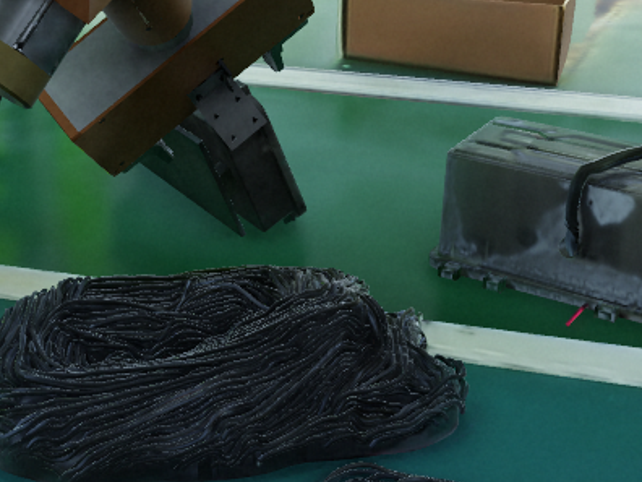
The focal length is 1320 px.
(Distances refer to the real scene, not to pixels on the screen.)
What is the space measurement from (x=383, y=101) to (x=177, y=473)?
588mm

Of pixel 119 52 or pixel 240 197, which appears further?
pixel 240 197

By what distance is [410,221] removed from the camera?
0.93 meters

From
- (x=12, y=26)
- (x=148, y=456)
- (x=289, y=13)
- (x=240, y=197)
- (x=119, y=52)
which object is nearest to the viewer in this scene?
(x=12, y=26)

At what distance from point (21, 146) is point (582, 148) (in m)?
0.45

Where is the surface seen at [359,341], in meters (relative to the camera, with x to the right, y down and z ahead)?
(0.019, 0.051, 0.676)

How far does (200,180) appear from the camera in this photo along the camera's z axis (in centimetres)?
90.2

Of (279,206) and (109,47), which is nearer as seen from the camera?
(109,47)

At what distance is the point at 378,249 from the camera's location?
2.915 ft

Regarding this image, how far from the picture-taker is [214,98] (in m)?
0.77

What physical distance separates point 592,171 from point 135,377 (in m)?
0.31

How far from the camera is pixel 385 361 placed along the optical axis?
2.199 feet

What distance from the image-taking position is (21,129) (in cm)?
108.1

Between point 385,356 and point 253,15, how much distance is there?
0.20m

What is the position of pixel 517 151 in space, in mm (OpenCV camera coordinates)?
(124, -56, 837)

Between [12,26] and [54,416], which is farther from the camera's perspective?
[54,416]

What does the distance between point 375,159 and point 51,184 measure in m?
0.25

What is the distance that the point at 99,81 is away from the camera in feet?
2.31

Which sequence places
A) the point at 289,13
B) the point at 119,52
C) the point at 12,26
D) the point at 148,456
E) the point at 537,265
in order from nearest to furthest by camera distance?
the point at 12,26
the point at 148,456
the point at 119,52
the point at 289,13
the point at 537,265

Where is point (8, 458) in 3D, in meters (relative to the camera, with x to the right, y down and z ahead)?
(-0.151, 0.105, 0.635)

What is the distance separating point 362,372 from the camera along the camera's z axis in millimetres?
665

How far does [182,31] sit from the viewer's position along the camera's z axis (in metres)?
0.69

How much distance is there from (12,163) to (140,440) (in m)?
0.44
